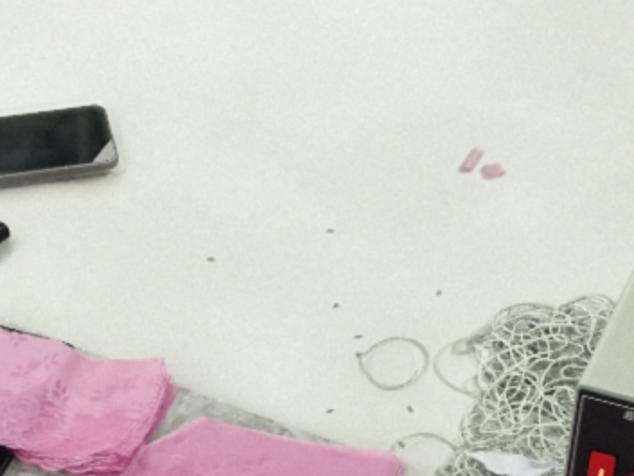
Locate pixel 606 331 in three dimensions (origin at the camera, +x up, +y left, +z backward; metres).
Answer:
(-0.067, -0.208, -2.317)

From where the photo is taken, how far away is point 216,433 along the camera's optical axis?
7.821ft

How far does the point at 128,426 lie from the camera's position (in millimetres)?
2375

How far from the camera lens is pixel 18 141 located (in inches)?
104.64

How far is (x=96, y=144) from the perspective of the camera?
2.655 metres

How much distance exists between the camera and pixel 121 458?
2.352 meters

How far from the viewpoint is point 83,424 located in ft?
7.828

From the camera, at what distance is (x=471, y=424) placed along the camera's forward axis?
2.417m

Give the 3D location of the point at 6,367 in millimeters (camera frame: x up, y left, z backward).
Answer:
(-98, 235, -2422)

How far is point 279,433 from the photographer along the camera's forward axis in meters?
2.396

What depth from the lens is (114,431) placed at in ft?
7.779
